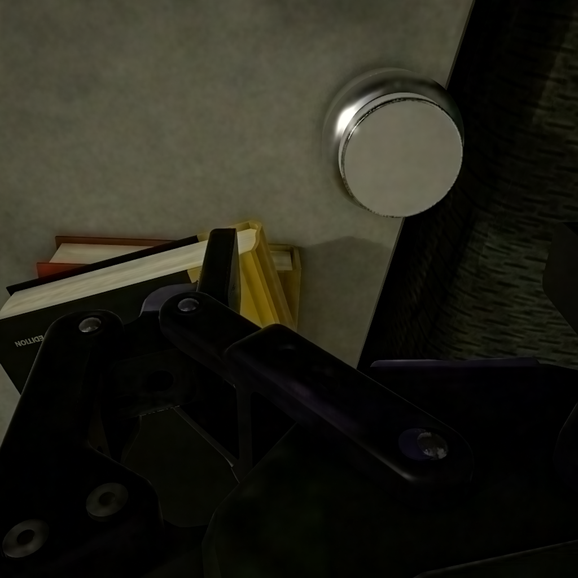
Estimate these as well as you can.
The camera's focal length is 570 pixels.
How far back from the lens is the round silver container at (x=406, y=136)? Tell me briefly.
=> Roughly 28.9 cm from the viewpoint.
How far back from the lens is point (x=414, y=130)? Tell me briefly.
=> Roughly 28.7 cm from the viewpoint.
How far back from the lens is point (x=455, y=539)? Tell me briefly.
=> Roughly 7.0 cm from the viewpoint.
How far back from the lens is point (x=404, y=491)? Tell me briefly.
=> Roughly 7.3 cm from the viewpoint.
